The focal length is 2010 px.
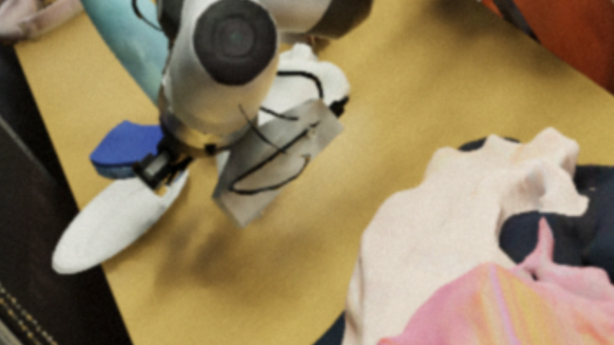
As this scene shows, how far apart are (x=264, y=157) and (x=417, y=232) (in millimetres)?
291

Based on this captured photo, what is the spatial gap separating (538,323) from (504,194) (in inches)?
6.72

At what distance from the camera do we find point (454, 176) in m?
1.544

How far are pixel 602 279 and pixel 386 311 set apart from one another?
0.164m

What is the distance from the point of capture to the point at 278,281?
1.750m

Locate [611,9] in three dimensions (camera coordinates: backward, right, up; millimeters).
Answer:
(-2375, 362, 194)

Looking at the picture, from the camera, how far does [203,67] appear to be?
159.5 cm

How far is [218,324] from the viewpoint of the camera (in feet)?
5.756

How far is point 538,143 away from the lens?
152.6 cm

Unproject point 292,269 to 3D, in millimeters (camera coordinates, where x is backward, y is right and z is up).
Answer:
(-1751, -13, -84)

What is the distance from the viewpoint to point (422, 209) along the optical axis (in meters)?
1.515

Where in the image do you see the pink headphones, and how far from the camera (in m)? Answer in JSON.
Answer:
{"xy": [16, 7], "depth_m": 2.836}

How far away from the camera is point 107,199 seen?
83.90 inches

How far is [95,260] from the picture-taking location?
200.1 centimetres
